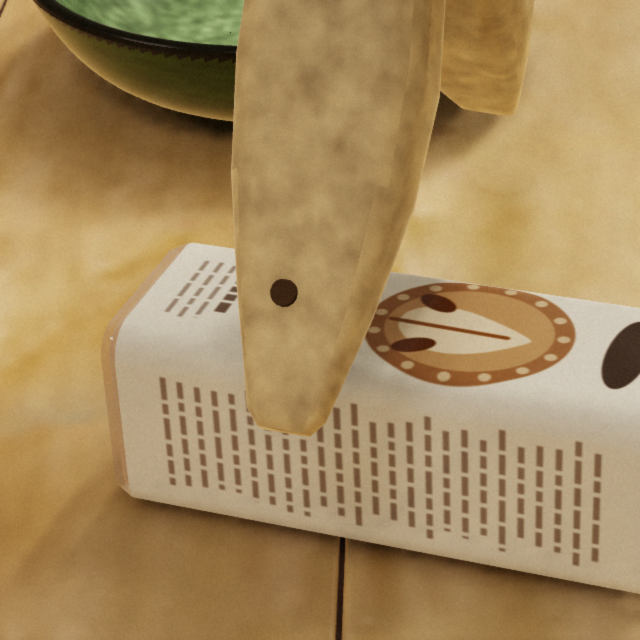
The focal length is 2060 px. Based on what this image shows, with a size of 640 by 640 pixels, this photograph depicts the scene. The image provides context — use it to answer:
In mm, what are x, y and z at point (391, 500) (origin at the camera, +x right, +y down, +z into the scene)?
(18, 46, 521)

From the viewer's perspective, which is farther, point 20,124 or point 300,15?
point 20,124

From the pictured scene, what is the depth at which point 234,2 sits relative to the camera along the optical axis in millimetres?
829

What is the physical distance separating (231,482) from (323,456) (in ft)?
0.10

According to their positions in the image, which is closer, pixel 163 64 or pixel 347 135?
pixel 347 135

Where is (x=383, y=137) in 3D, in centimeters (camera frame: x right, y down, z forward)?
(1.3, -3.9, 43.6)

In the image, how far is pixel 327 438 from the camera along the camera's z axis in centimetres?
51.8

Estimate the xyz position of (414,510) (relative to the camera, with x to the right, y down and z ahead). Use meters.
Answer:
(0.024, 0.048, 0.520)

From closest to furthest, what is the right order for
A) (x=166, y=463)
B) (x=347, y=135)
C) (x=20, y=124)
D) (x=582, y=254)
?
(x=347, y=135), (x=166, y=463), (x=582, y=254), (x=20, y=124)

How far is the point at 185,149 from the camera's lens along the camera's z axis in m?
0.74

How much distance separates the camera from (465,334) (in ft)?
1.70

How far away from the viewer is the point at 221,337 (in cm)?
52.3

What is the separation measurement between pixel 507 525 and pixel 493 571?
0.02 m

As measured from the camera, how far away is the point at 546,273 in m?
0.65

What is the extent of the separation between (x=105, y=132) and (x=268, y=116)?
12.53 inches

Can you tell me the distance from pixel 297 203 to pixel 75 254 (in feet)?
0.81

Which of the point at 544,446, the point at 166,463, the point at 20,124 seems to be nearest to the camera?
the point at 544,446

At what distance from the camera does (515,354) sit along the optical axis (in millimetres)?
509

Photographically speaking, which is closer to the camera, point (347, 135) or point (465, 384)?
point (347, 135)

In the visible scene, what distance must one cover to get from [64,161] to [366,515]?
25.6cm

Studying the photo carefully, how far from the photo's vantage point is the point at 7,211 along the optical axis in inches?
27.76

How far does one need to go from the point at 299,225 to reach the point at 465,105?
146 millimetres

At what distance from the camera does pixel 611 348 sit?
1.672ft
